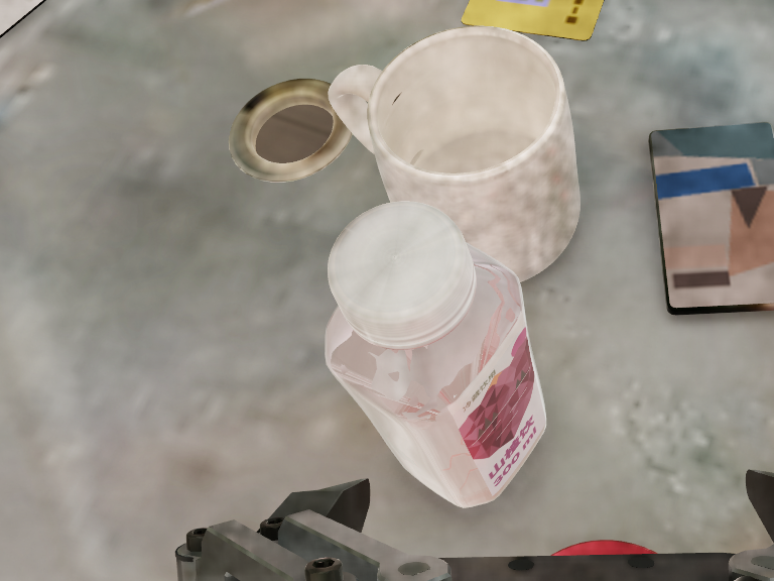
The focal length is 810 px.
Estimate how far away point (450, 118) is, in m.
0.420
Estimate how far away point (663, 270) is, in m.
0.394
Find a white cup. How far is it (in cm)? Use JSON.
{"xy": [462, 128], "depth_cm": 43.0}
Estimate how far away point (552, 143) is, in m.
0.339
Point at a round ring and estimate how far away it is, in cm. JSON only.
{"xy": [294, 171], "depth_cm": 46.1}
